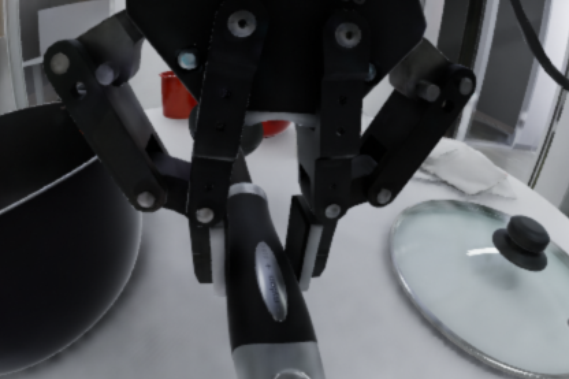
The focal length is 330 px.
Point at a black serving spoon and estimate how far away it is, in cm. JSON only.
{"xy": [287, 375], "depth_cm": 9.0}
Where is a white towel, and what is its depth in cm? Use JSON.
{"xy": [472, 179], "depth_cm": 40.3}
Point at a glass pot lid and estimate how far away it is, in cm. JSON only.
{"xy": [531, 322], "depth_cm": 18.9}
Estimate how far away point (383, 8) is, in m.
0.073
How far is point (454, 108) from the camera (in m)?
0.094
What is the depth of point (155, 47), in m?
0.071
